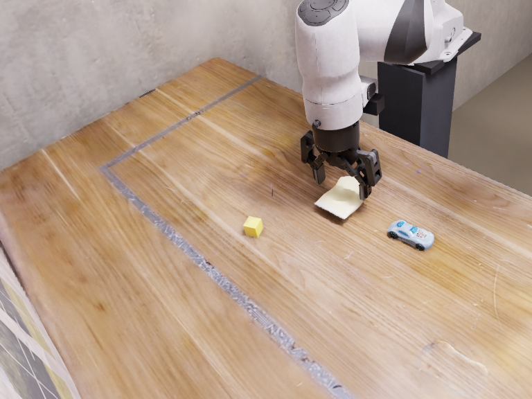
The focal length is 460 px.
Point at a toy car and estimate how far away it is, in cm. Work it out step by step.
Pixel: (414, 236)
Opposite edges: (390, 225), (432, 244)
Apparent size = √((432 - 390)² + (244 - 225)²) = 46 px
Physical size ≈ 7.4 cm
Distance from the camera = focal length · physical size / apparent size = 460 · 7.4 / 46 = 74.0 cm
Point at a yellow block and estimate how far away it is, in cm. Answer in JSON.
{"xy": [250, 230], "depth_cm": 81.9}
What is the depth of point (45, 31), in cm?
108.8
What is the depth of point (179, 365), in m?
0.673
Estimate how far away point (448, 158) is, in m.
2.154
